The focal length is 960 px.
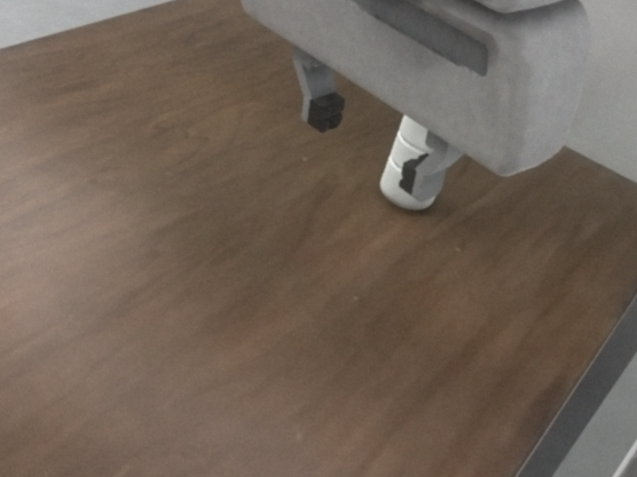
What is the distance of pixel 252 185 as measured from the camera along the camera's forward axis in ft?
2.680

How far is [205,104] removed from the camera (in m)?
0.910

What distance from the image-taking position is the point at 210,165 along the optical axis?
826mm

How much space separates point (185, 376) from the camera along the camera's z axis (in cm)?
61.3

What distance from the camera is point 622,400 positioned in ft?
6.370

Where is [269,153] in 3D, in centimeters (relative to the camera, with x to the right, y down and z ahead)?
(-4.4, -7.6, 86.7)

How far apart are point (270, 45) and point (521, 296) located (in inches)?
17.07

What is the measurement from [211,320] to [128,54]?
1.281 ft

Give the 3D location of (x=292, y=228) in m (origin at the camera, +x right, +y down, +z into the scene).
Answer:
(-0.021, -0.008, 0.781)

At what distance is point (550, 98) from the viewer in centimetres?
40.9

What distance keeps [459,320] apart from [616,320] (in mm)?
151

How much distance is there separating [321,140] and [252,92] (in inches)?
3.75

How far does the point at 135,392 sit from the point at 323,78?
226 mm

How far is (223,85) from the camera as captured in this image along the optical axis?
0.951m

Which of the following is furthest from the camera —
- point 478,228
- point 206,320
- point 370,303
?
point 478,228

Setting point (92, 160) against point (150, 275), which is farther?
point (92, 160)

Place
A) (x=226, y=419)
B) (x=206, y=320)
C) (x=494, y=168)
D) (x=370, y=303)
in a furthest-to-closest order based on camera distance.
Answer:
(x=370, y=303)
(x=206, y=320)
(x=226, y=419)
(x=494, y=168)

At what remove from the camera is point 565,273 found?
834 millimetres

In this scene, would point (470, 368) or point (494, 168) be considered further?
point (470, 368)

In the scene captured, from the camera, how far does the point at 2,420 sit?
0.547 meters

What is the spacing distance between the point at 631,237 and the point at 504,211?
0.432ft

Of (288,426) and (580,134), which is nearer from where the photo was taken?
(288,426)

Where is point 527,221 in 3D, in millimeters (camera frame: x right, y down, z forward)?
(195, -16, 891)
